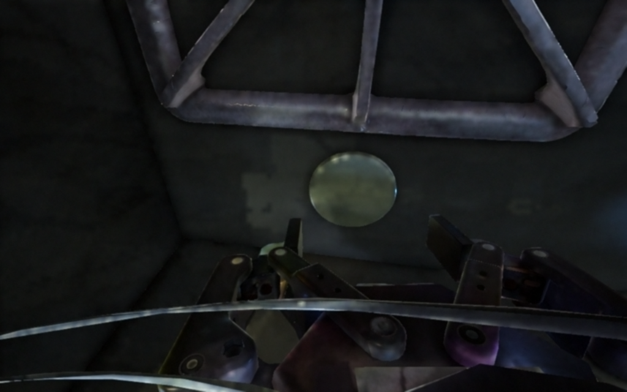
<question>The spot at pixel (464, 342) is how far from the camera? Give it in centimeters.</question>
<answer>6.7</answer>
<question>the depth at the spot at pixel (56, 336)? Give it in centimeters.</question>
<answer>14.6</answer>
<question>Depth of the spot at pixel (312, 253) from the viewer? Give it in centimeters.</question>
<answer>25.1</answer>
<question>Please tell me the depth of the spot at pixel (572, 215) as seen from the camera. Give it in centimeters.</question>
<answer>19.5</answer>
